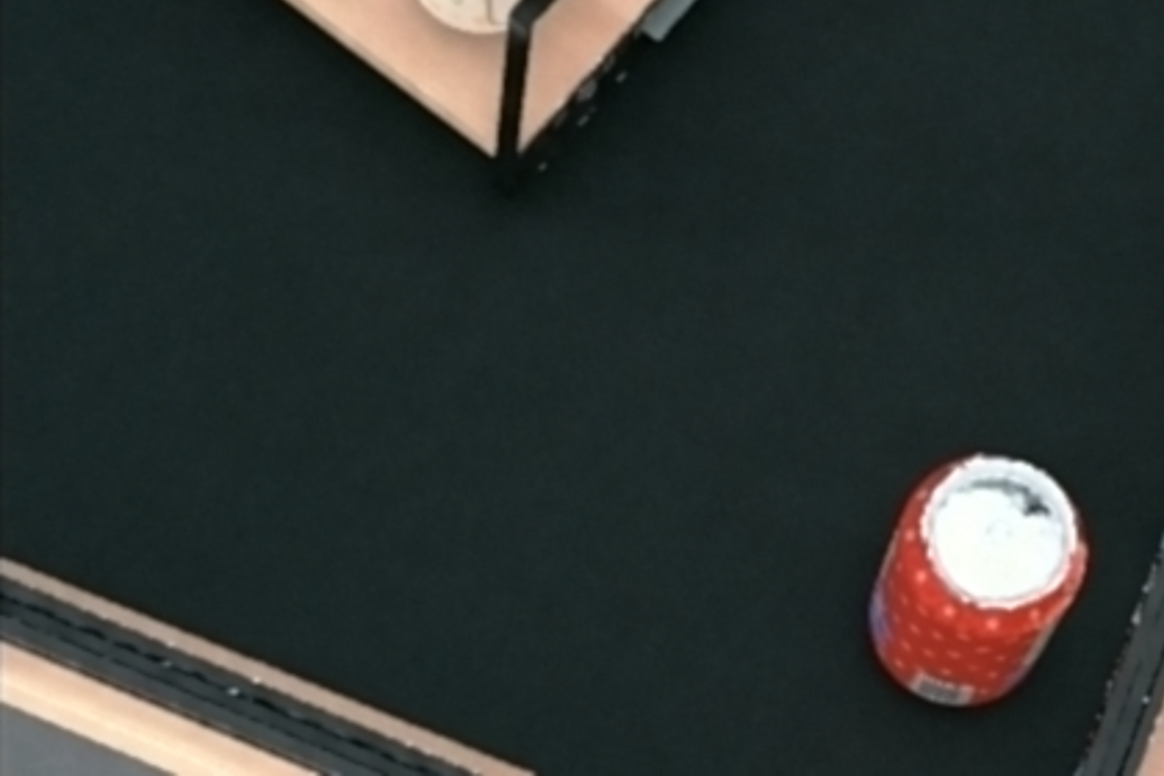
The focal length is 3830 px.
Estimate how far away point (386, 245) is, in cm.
148.0
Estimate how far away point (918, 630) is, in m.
1.364
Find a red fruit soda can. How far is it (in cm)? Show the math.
Pixel: (960, 636)
Edges: (895, 540), (1056, 620)
Size in pixels = sqrt((1056 - 895)^2 + (620 - 540)^2) = 180 px
Real size ≈ 6.3 cm
Depth = focal length * real size / size in pixels = 3830 * 6.3 / 180 = 134.1 cm
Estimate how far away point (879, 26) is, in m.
1.538
